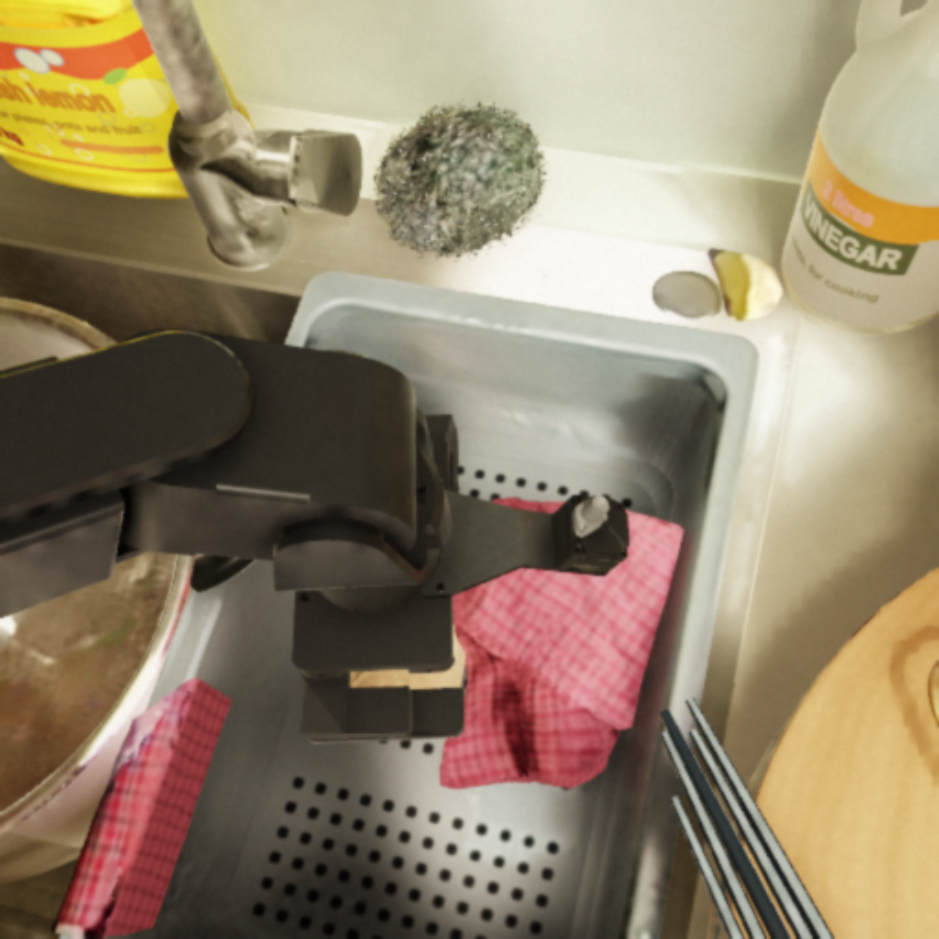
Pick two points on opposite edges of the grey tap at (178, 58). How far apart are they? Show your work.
Real size ~ 2.3 cm
Endpoints: (161, 66), (208, 45)
Size in pixels = sqrt((208 - 161)**2 + (66 - 45)**2) = 51 px
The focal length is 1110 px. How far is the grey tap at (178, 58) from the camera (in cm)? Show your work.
Depth = focal length * real size / size in pixels = 1110 * 2.3 / 51 = 50.1 cm
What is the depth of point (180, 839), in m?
0.514
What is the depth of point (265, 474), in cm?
35.4
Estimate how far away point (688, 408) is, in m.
0.578
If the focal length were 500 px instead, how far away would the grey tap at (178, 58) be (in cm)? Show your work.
Depth = focal length * real size / size in pixels = 500 * 2.3 / 51 = 22.5 cm
